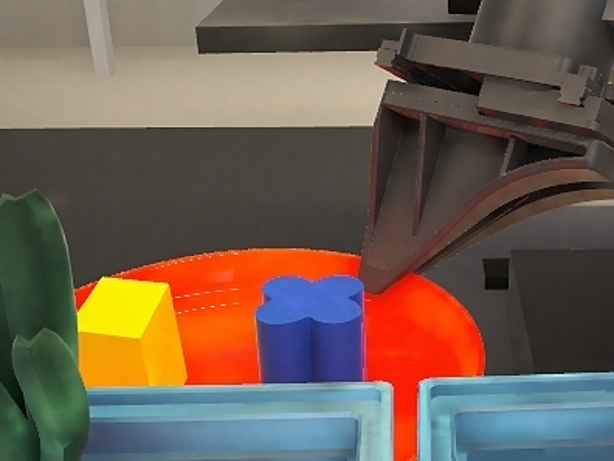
### Give me the depth of the surface at x=538, y=36. Report lengths in millimetres. Reply in plain English.
In this image, the depth of the surface at x=538, y=36 is roughly 337 millimetres.

### What's the distance from my viewpoint to the surface at x=411, y=120 in millimetres? Reply in plain English.
Looking through the camera, the surface at x=411, y=120 is about 387 millimetres away.

### Compared to the surface at x=267, y=443, how much farther from the lens is the surface at x=557, y=104 in millimetres? Reply in plain English.
From the camera, the surface at x=557, y=104 is more distant than the surface at x=267, y=443 by 128 millimetres.

